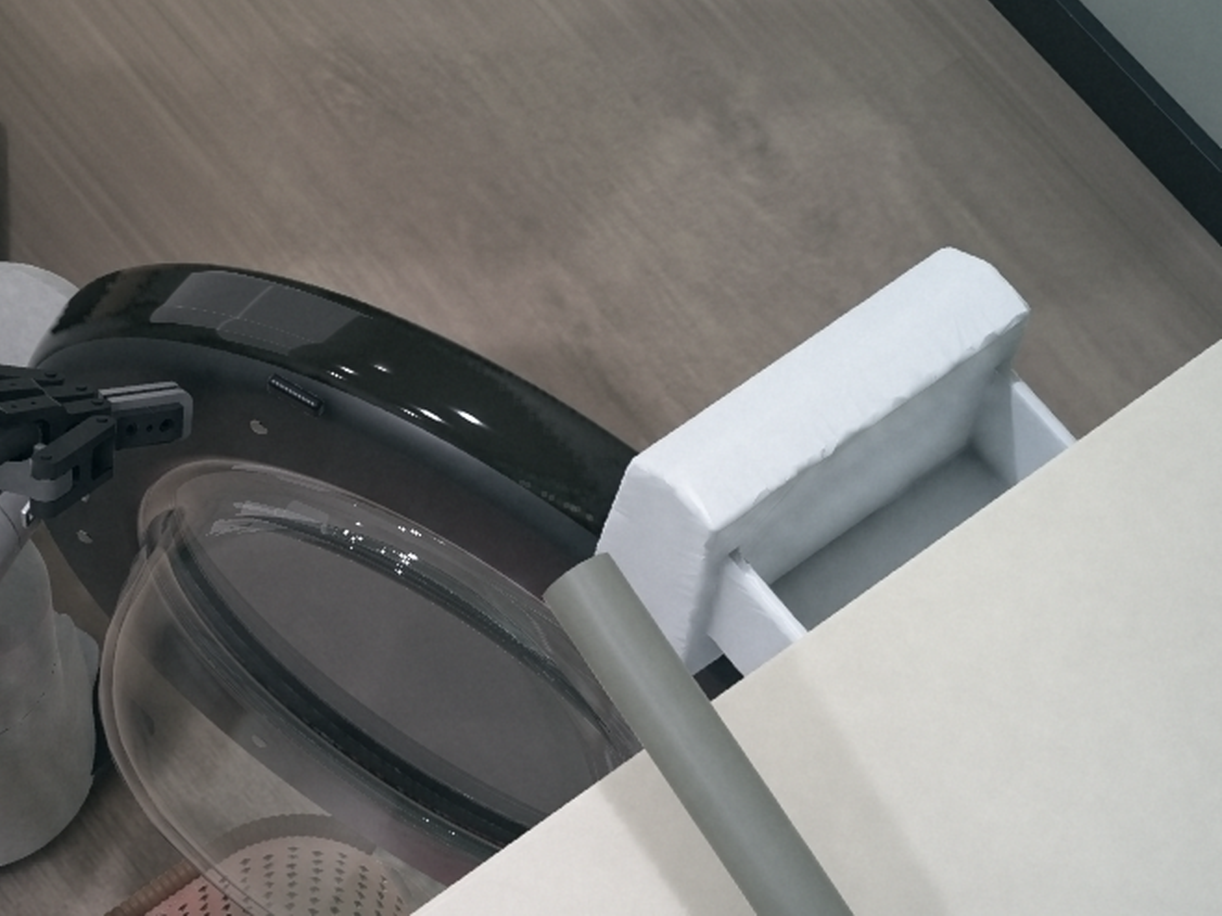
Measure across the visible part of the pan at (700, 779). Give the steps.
Physical span: about 2.5 cm
Edge pixels: (662, 776), (729, 730)
Span in pixels = sqrt((729 - 662)^2 + (776 - 730)^2) = 81 px
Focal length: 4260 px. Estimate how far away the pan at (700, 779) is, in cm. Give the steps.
Depth = focal length * physical span / span in pixels = 4260 * 2.5 / 81 = 131.5 cm
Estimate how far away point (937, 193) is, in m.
2.589
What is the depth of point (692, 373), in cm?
252.4
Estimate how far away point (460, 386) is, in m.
1.743
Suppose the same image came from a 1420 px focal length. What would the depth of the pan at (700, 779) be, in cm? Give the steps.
Depth = focal length * physical span / span in pixels = 1420 * 2.5 / 81 = 43.8 cm
